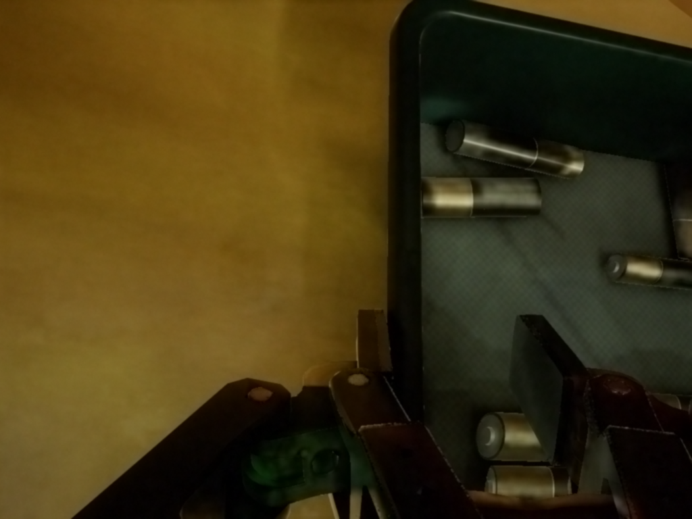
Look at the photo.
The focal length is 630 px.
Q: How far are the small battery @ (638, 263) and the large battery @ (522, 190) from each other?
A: 2.1 inches.
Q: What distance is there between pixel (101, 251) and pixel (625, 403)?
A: 6.0 inches.
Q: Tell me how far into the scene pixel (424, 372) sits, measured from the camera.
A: 8.2 inches.
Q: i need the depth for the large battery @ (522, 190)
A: 8.8 inches.
